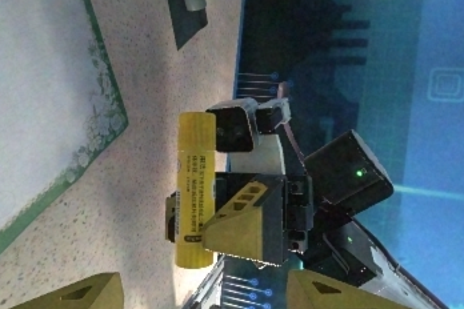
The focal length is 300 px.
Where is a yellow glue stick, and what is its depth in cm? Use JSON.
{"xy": [187, 249], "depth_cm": 18.0}
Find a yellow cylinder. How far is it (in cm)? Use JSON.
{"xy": [194, 136], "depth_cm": 18.5}
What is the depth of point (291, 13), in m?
0.760
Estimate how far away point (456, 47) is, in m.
0.662
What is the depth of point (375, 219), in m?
0.703
